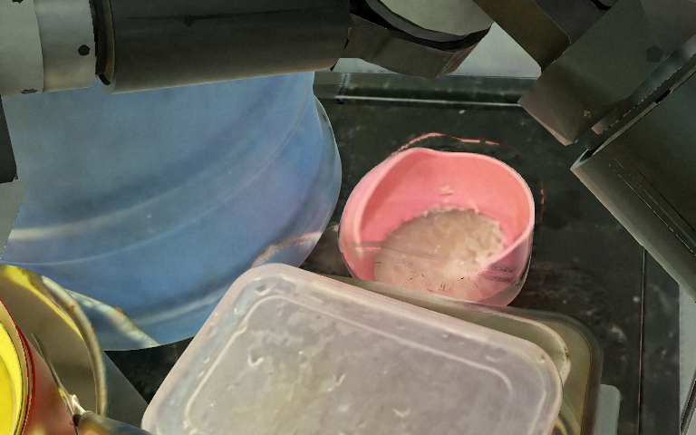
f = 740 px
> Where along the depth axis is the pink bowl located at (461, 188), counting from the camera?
That's 53.4 centimetres.
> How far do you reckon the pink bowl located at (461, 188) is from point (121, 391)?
Close to 26.9 centimetres.
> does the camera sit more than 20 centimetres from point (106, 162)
yep
